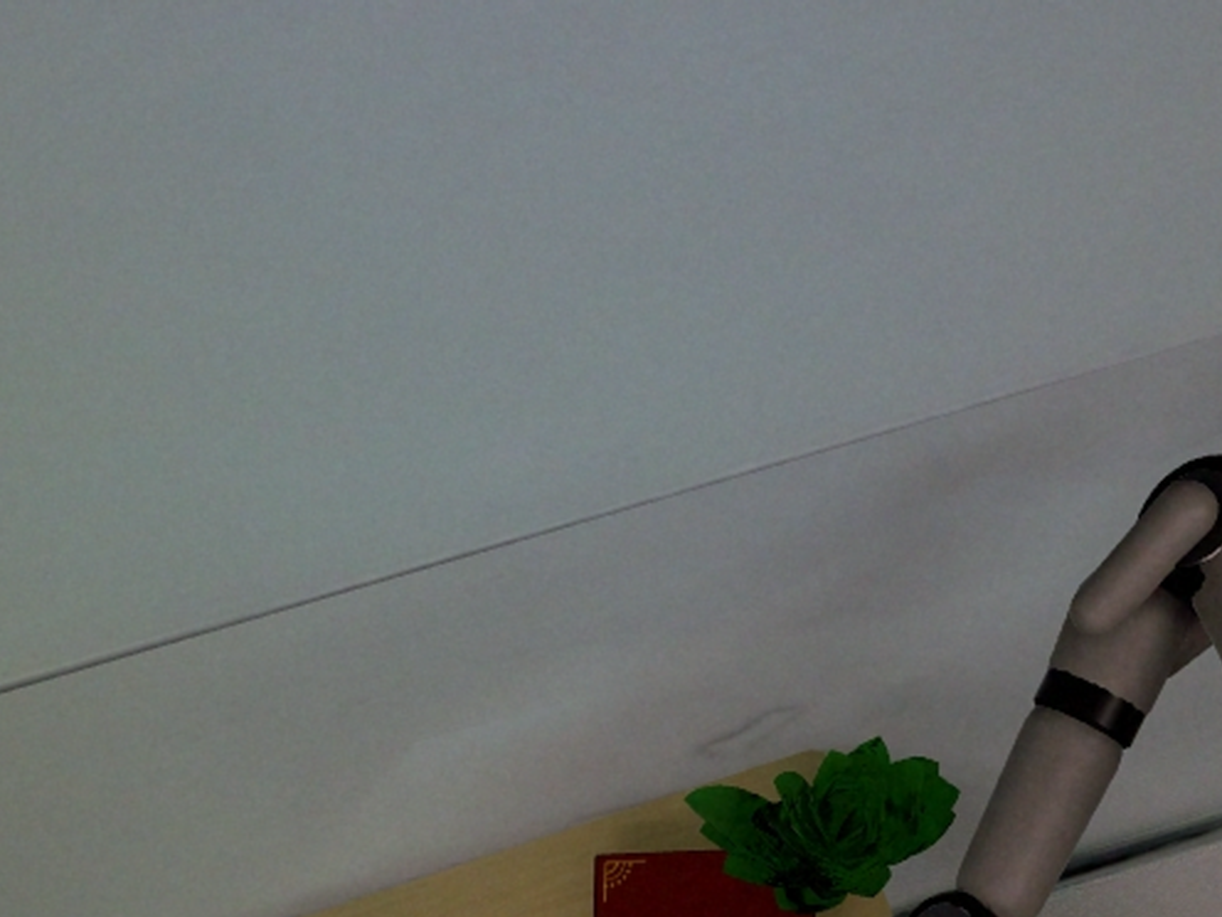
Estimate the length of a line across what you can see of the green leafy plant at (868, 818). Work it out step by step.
Physical size ≈ 18.7 cm
Edge pixels: (724, 860), (960, 792)
Size in pixels = √((960 − 724)² + (860 − 792)²) = 246 px
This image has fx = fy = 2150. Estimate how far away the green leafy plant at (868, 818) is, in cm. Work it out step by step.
Distance = focal length × physical size / size in pixels = 2150 × 18.7 / 246 = 163.4 cm
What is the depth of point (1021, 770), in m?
1.24
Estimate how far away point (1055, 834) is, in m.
1.23
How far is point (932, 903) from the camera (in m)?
1.24
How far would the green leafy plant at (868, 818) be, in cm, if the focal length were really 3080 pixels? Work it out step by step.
Distance = focal length × physical size / size in pixels = 3080 × 18.7 / 246 = 234.1 cm
